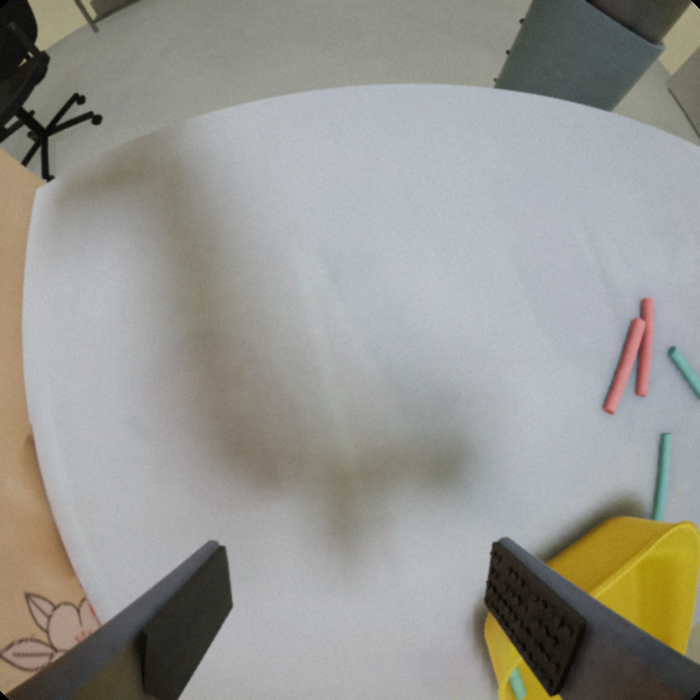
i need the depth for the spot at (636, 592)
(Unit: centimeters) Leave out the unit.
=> 15.8
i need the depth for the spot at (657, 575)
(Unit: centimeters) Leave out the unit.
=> 13.9
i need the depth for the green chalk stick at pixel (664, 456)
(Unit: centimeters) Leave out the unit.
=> 16.8
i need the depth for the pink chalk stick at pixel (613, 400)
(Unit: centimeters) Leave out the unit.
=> 17.2
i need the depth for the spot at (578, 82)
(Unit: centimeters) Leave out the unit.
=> 25.3
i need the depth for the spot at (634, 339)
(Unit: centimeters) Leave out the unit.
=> 17.5
